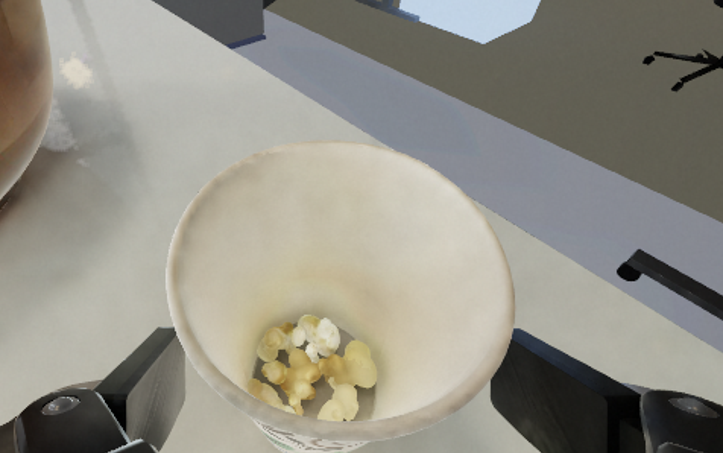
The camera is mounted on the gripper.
Q1. Depth check: which is nearer the camera, the surface at 593,440 or the paper cup at 292,222? Answer in a sentence.
A1. The nearer to the camera, of the surface at 593,440 and the paper cup at 292,222, is the surface at 593,440.

Q2. Find the distance between the surface at 34,2 and the camera. (in centimeters) Answer in a sentence.
A2. The surface at 34,2 appears at a camera distance of 15.7 centimeters.

Q3. I need the actual distance from the paper cup at 292,222 to the surface at 593,440, not the on-screen one. (in centimeters) Answer in a sentence.
A3. The surface at 593,440 lies at a distance from the paper cup at 292,222 of about 9.8 centimeters.

Q4. Please identify which of the surface at 268,76 and the surface at 108,263 is nearest the camera. Answer in a sentence.
A4. Between the surface at 108,263 and the surface at 268,76, the nearer to the camera turns out to be the surface at 108,263.

Q5. Could you check if the surface at 75,269 is closer to the camera than 10 centimeters? (Y/N)
A5. N

Q6. distance from camera to the surface at 204,136? (in centimeters) Answer in a sentence.
A6. The surface at 204,136 lies at roughly 28.3 centimeters from the camera.

